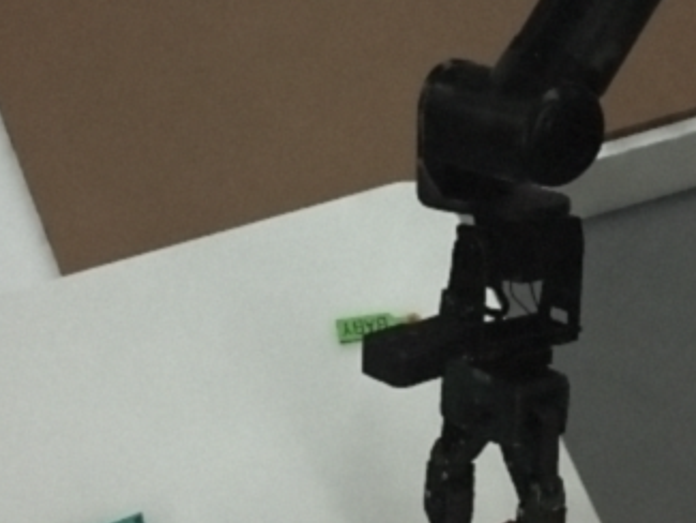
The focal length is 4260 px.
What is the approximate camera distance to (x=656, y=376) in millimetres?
4287

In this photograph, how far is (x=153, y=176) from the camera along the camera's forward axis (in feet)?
14.178

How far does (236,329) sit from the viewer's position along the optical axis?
11.012ft

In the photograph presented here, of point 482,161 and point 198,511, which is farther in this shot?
point 198,511

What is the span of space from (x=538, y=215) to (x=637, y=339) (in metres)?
1.348

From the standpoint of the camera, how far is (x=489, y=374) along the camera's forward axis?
303.0cm

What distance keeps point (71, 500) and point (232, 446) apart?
131 mm

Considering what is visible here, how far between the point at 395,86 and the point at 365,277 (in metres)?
1.019

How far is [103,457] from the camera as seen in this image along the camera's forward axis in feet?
10.769

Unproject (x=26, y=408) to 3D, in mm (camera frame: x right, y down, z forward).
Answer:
(-249, 114, 3313)

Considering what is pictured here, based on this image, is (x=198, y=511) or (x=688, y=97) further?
(x=688, y=97)

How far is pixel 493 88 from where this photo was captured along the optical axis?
298.0 cm

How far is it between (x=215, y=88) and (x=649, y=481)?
61.5cm

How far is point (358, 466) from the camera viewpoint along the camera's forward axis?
128.79 inches

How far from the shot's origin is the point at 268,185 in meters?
4.310

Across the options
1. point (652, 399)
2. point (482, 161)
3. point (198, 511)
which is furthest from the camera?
point (652, 399)

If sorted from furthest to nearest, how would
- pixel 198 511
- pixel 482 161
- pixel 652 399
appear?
pixel 652 399 > pixel 198 511 > pixel 482 161

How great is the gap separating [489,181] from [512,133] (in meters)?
0.109

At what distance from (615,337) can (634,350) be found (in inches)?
0.99

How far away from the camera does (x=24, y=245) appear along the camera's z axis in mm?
4295

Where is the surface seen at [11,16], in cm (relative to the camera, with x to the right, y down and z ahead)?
(-35.2, -25.6, 446.2)

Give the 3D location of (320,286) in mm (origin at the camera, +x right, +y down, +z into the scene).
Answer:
(-22, 20, 3381)
